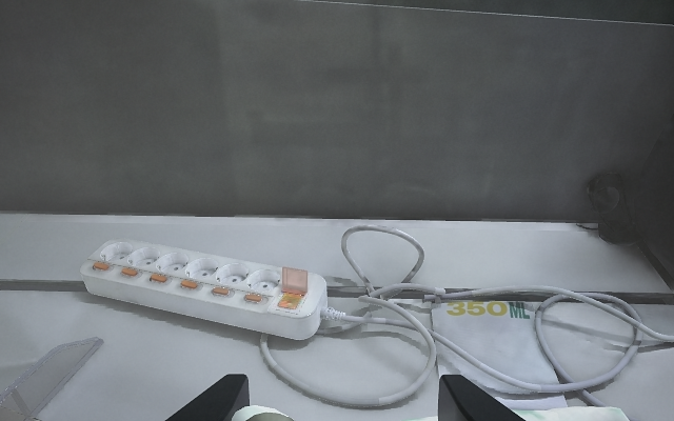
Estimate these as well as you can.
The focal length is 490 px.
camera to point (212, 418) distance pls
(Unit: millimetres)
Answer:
76 millimetres.
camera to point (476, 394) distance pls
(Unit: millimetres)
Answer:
85 millimetres.
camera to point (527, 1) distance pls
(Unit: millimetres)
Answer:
581 millimetres.
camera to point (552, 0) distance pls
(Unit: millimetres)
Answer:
580 millimetres.
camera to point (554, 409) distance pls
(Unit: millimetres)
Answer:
110 millimetres.
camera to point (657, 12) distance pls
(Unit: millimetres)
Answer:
583 millimetres.
